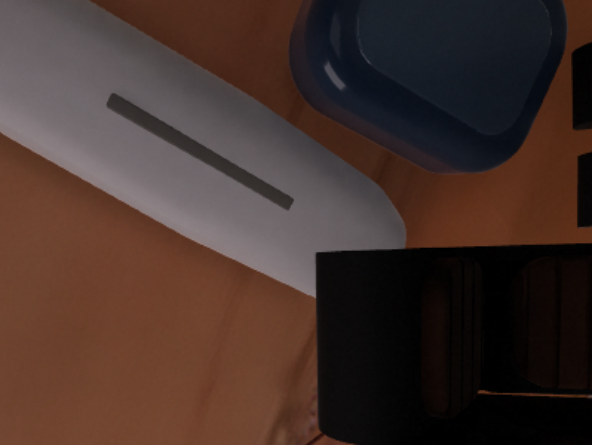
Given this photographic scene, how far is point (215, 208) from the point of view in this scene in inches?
4.00

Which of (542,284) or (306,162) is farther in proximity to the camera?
(306,162)

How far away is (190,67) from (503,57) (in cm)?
7.1

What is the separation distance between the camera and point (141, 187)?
98mm

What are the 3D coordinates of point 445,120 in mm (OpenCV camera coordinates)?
(34, -22, 110)

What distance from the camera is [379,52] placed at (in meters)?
0.103

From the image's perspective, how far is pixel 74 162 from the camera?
0.095 meters

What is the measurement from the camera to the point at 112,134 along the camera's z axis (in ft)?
0.309

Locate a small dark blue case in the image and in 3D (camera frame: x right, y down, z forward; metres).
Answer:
(428, 36), at (0.028, -0.039, 0.107)

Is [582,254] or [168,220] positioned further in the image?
[168,220]

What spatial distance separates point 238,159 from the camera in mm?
102

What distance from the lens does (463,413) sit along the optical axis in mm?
62

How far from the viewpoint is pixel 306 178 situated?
0.108 metres

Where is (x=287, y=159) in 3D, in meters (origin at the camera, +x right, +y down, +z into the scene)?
(-0.002, -0.013, 0.107)

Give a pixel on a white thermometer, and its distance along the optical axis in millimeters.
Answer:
(71, 82), 91 millimeters

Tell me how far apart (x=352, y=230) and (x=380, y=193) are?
13 mm

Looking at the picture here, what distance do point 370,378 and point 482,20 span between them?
3.81 inches
